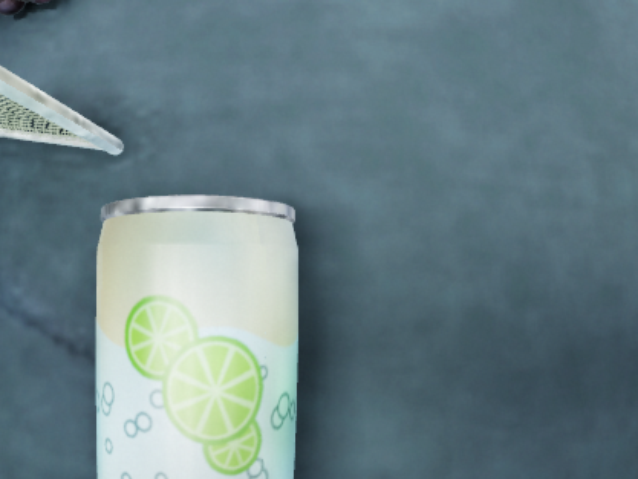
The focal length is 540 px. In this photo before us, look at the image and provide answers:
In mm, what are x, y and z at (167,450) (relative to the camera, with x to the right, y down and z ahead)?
(-33, 49, 115)

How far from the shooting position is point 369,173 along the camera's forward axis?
0.583 feet

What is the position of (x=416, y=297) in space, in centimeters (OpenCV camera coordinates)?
(3.2, 1.8, 17.4)

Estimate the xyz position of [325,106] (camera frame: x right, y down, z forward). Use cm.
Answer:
(0.3, -4.4, 18.0)

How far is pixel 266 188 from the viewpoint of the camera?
0.177 m

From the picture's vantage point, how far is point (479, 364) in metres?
0.172

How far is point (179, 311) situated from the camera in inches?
4.65

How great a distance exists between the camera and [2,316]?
17.3 centimetres

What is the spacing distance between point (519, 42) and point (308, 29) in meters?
0.078

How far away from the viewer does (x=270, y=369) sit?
12.7 cm

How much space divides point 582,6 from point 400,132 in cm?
9.4

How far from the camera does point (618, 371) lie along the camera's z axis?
17.1 cm

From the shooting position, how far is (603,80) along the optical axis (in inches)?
7.12

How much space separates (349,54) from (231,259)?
9.5 cm

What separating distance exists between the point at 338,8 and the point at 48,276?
5.58 inches

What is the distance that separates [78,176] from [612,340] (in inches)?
7.80

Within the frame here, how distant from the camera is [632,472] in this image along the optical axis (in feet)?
0.551
